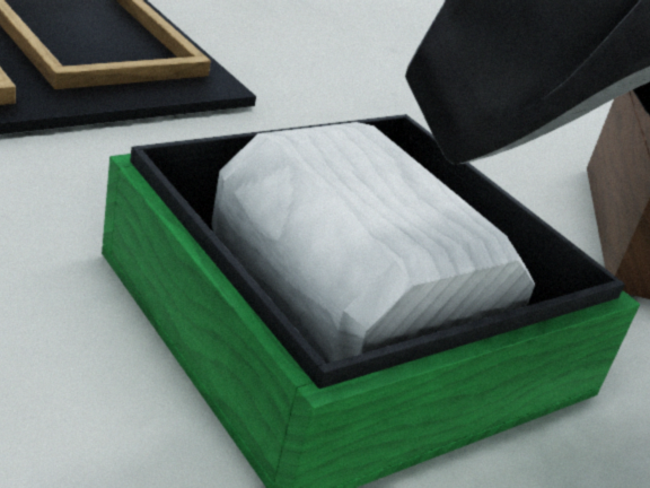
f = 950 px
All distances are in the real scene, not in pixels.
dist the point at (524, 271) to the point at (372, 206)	3.5 cm
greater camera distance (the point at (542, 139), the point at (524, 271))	The point at (542, 139)
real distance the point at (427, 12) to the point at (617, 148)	16.9 cm
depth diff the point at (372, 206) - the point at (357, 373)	3.0 cm
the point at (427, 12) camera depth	44.1 cm
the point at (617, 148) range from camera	29.7 cm
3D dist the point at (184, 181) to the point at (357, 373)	8.1 cm
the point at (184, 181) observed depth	23.1 cm
